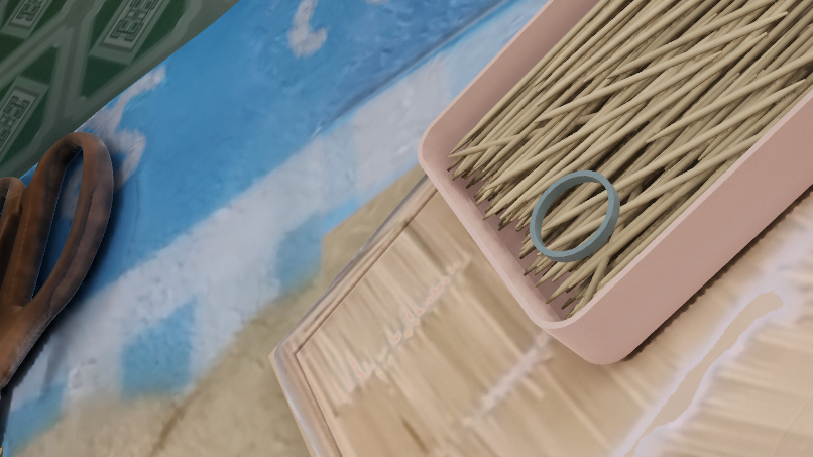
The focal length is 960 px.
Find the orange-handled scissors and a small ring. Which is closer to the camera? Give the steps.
Orange-handled scissors: pixel (21, 213), depth ≈ 42.6 cm
Small ring: pixel (611, 210), depth ≈ 19.4 cm
Compare the depths: 19.4 < 42.6
Answer: small ring
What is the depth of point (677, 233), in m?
0.180
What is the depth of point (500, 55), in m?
0.232
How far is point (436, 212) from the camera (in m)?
0.257
